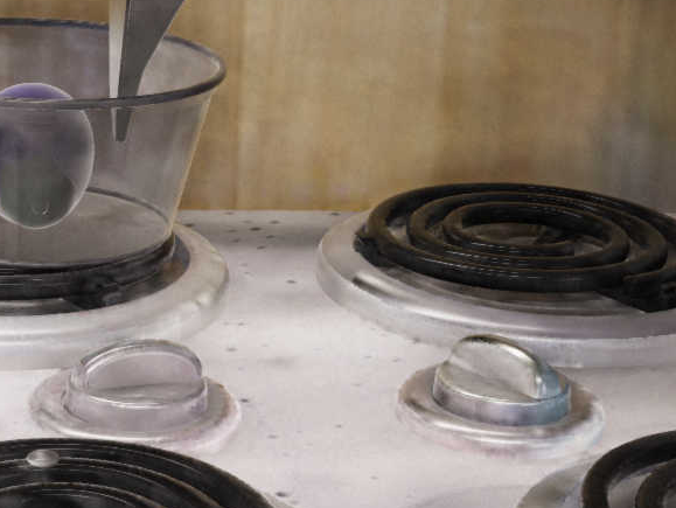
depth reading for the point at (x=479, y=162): 26.6 in
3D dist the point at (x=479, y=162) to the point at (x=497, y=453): 8.3 in
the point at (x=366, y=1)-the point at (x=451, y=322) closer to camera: the point at (x=451, y=322)
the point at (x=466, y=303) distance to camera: 21.9 in
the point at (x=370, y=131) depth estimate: 26.2 in
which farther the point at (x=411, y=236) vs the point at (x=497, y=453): the point at (x=411, y=236)
